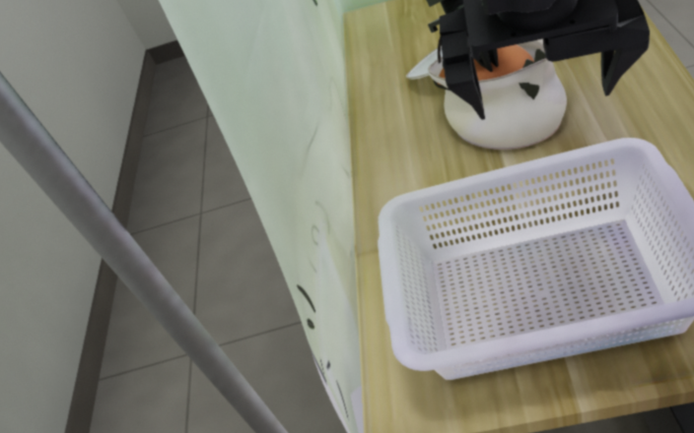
The distance between the camera and the white round container seen at (509,111) comes out to 36.7 inches.
Looking through the camera, point (456,358) is about 25.1 inches away.
The distance from the camera to point (124,354) minus the distance to the white plastic basket seen at (418,257) comes out to 43.5 inches.
A straight line from the white plastic basket seen at (418,257) to the white round container seen at (509,111) would be 10.5 inches long.
The distance from the camera to point (199,205) is 92.4 inches.
From where the picture was taken, point (520,243) is about 33.2 inches away.
